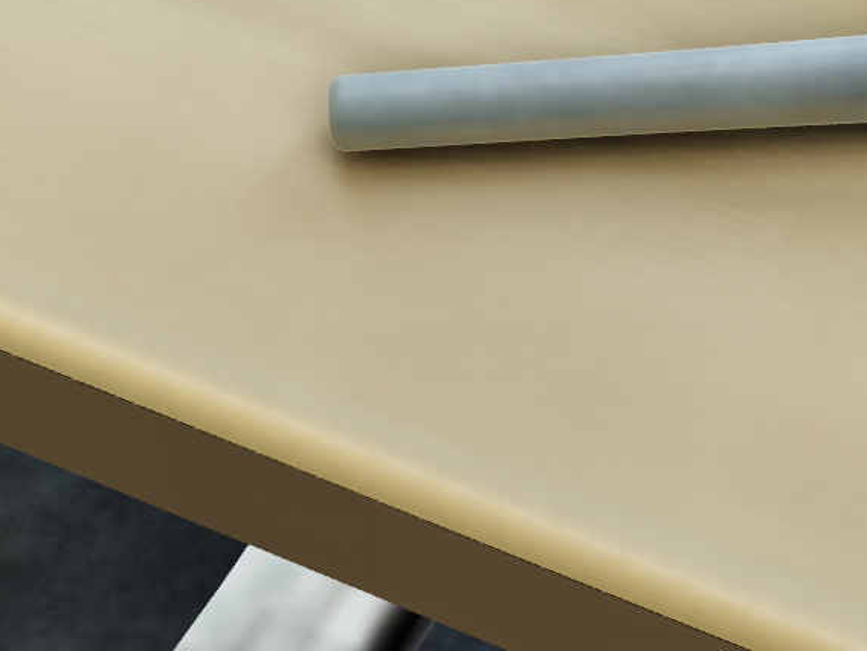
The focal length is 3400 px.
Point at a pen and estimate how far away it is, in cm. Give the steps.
Pixel: (451, 97)
Endpoints: (651, 52), (657, 132)
Apparent size = √((657 − 651)² + (132 − 52)²) = 80 px
Real size ≈ 1.0 cm
Depth = focal length × real size ÷ apparent size = 3400 × 1.0 ÷ 80 = 42.5 cm
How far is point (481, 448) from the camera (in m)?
0.409
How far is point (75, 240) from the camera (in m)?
0.428
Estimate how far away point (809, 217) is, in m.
0.429
